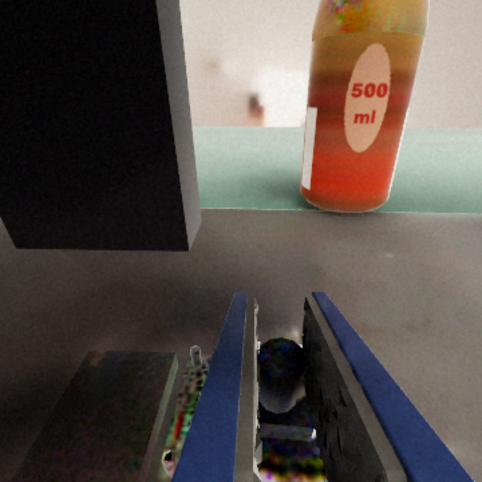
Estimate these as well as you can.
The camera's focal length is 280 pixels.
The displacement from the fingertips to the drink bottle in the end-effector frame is 5.6 centimetres right, 8.7 centimetres up and 12.2 centimetres forward.
